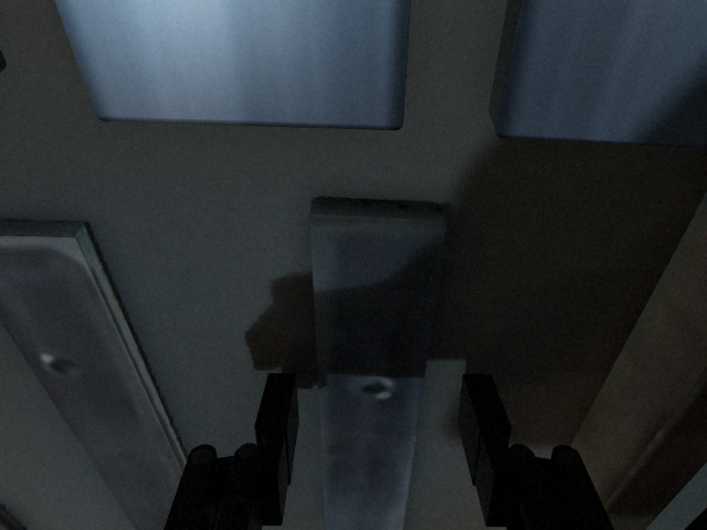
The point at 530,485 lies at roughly 0.113 m from the camera.
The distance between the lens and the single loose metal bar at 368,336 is 0.134 m.
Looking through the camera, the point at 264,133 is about 0.103 m away.
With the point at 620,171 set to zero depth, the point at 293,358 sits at 0.041 m.
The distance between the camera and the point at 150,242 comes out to 0.121 m.
